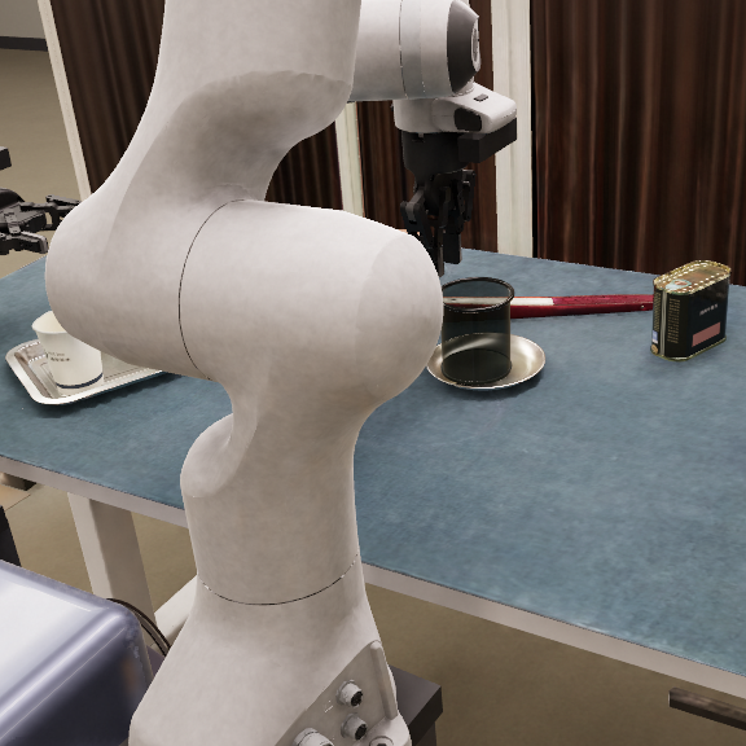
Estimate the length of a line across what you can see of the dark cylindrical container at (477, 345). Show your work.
True span ≈ 12.9 cm
Endpoints: (477, 277), (477, 384)
Apparent span = 384 - 277 = 107 px
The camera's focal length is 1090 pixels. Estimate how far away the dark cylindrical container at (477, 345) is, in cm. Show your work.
Depth = focal length * true span / apparent span = 1090 * 12.9 / 107 = 131.4 cm
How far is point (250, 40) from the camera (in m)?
0.580
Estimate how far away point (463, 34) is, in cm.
103.7
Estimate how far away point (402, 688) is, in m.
0.809
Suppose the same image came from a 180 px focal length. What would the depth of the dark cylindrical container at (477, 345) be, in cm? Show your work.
Depth = focal length * true span / apparent span = 180 * 12.9 / 107 = 21.7 cm
